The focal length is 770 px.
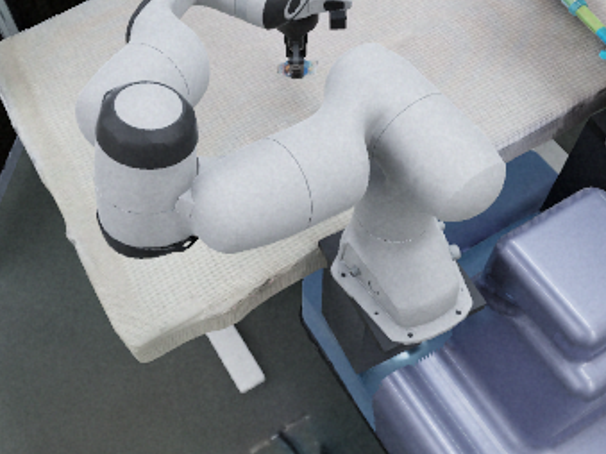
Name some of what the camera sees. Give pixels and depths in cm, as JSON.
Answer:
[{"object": "toy", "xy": [580, 4], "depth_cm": 144.5}]

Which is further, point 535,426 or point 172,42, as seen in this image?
point 535,426

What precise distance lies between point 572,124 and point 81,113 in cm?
94.9

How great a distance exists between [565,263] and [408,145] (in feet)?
1.47

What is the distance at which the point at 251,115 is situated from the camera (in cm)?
138.0

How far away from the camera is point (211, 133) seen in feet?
4.47

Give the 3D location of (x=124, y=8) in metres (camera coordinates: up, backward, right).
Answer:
(0.441, -1.505, -0.358)

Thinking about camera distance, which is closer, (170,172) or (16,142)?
(170,172)

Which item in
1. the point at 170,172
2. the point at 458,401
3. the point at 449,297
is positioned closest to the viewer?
the point at 170,172

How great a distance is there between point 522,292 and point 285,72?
0.53m

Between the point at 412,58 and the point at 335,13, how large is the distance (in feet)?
0.96

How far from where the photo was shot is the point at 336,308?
1.41 metres

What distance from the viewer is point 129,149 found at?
723 mm

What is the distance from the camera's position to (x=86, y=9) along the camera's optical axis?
1.50m

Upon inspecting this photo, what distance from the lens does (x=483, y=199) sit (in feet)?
2.88

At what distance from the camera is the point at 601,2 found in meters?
1.48

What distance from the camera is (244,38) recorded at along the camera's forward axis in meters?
1.46

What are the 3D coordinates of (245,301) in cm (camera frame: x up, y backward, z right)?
(-11.9, -125.2, -9.3)
